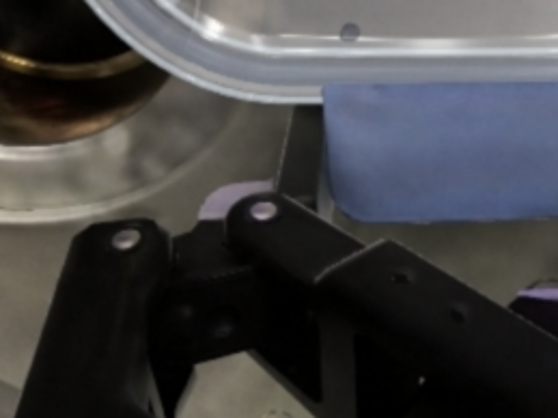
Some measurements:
Quick one: depth of the spot at (31,330), in centimetres? Leave out the unit.

20.1

What's nearer the camera in this picture, the spot at (220,345) or the spot at (132,365)?

spot at (132,365)

What distance is the spot at (360,367) from the camera at, in centimetres? Leave out the unit.

9.6

